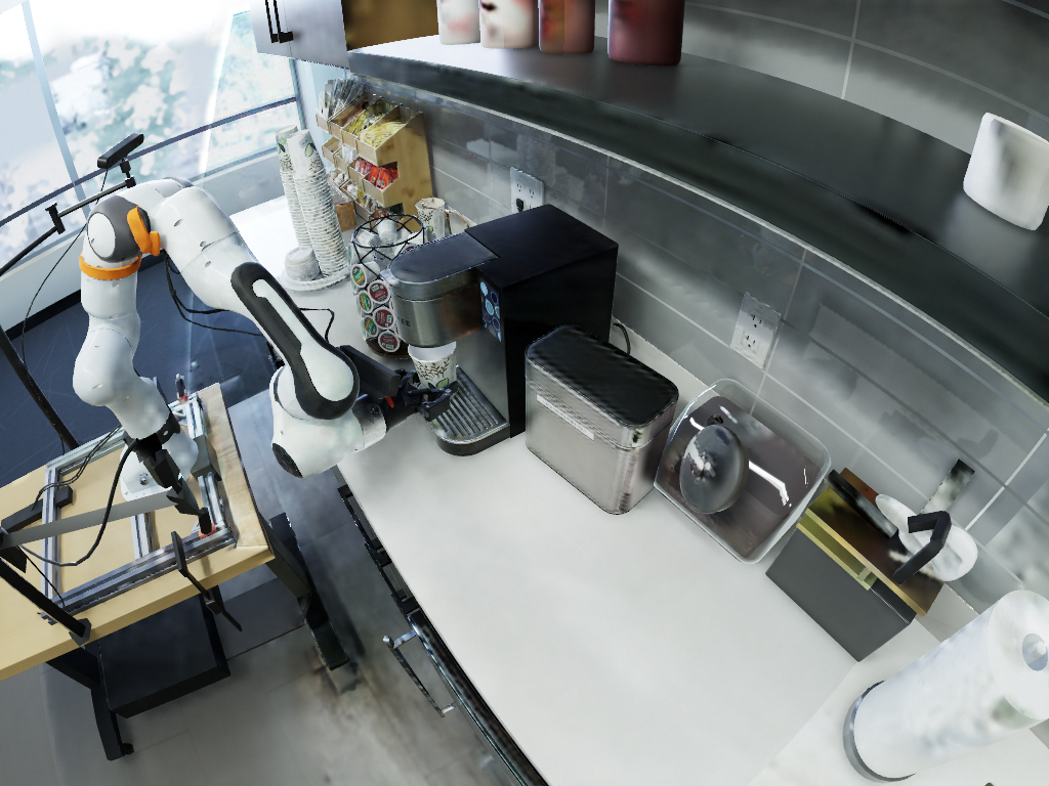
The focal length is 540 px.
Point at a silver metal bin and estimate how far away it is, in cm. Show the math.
Pixel: (588, 433)
Edge pixels: (525, 375), (659, 459)
Apparent size = sqrt((659 - 525)**2 + (459 - 375)**2) = 158 px
Real size ~ 24.8 cm
Depth = focal length * real size / apparent size = 540 * 24.8 / 158 = 84.8 cm
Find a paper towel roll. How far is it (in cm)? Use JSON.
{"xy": [981, 683], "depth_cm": 33.4}
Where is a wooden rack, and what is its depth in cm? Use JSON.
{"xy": [399, 151], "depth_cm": 136.5}
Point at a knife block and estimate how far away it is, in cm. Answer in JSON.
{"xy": [884, 579], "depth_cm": 54.9}
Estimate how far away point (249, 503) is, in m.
1.051
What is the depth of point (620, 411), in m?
0.740
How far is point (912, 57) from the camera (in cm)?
39.3
